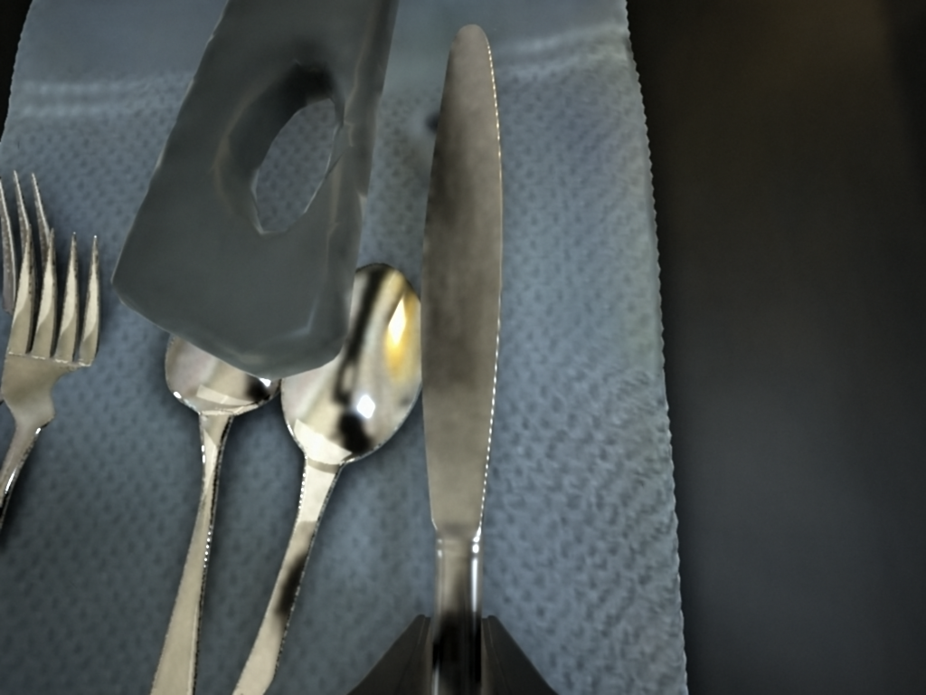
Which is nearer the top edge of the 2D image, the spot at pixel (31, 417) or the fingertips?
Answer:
the spot at pixel (31, 417)
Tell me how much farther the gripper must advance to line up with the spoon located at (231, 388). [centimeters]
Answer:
5.9cm
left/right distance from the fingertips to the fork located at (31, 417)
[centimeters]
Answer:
left: 12.0cm
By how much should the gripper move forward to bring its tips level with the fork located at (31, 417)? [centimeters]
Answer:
6.5cm
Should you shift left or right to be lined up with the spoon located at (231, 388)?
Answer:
left
